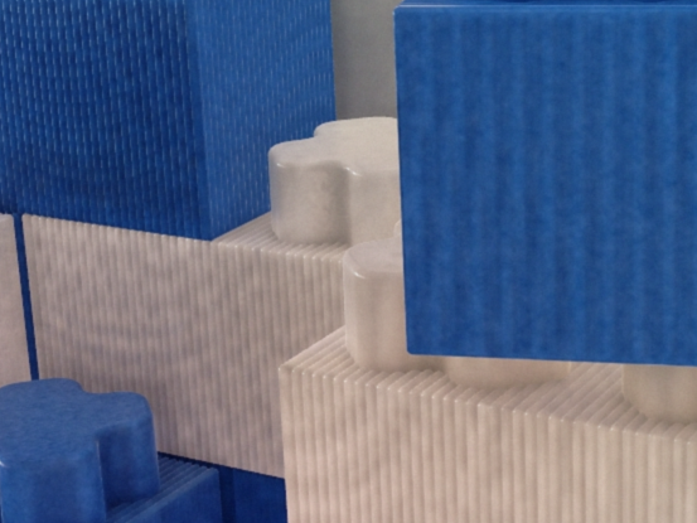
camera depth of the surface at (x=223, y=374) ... 1139 mm
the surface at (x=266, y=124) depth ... 1149 mm
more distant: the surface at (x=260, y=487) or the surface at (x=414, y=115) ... the surface at (x=260, y=487)
